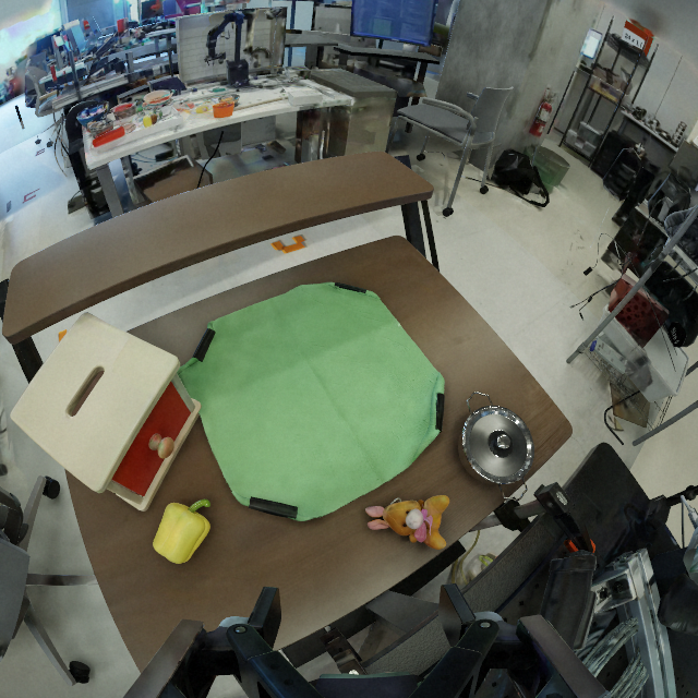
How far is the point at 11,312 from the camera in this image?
0.295 m

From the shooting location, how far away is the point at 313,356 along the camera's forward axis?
1.516ft

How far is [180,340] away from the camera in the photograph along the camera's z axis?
0.454 m

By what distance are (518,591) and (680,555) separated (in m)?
0.232

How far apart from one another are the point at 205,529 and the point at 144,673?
26.5cm

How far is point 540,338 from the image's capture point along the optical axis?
151.1 centimetres

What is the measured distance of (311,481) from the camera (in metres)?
0.371

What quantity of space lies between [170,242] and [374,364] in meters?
0.298

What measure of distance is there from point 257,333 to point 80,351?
23.3 centimetres

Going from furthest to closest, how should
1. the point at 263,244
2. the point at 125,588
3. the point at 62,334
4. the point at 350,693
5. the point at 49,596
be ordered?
1. the point at 263,244
2. the point at 62,334
3. the point at 49,596
4. the point at 125,588
5. the point at 350,693

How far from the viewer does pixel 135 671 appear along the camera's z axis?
61.3 centimetres

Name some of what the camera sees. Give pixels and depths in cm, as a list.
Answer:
- pot (479, 478): 38.3 cm
- green cloth (369, 398): 43.8 cm
- yellow bell pepper (177, 522): 29.1 cm
- wooden box (96, 344): 30.9 cm

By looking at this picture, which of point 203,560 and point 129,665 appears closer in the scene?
point 203,560

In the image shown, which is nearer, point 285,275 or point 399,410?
point 399,410

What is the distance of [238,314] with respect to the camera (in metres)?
0.486

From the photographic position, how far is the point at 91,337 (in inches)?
12.29

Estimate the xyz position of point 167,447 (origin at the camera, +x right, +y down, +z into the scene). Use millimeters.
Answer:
(-178, 97, 314)

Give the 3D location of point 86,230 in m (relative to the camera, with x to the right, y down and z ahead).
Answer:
(-0.361, -0.163, 0.384)
